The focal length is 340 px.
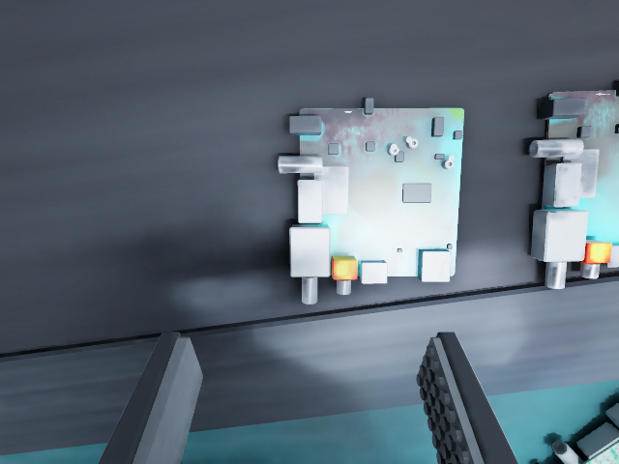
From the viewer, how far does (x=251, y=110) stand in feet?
0.614

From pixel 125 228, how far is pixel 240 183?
0.233 feet

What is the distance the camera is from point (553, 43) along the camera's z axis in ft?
0.599

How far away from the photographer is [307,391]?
0.204m

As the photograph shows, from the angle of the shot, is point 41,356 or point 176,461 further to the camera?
point 41,356

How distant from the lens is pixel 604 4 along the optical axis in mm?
180

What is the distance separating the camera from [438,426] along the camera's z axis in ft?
0.275

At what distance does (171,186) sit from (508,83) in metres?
0.192

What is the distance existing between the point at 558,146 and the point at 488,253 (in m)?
0.065

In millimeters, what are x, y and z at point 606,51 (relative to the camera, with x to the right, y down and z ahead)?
(158, -96, 183)

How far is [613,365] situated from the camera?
0.664ft

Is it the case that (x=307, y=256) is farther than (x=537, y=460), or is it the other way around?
(x=537, y=460)

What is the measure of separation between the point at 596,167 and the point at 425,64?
0.108 metres

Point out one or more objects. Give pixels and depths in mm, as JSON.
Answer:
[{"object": "circuit board", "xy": [392, 177], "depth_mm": 189}]

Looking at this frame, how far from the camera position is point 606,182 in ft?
0.623

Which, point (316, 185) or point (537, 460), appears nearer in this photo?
point (316, 185)

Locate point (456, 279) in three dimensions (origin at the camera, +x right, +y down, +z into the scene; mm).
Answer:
(86, 28, 201)

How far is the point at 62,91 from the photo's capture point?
185mm
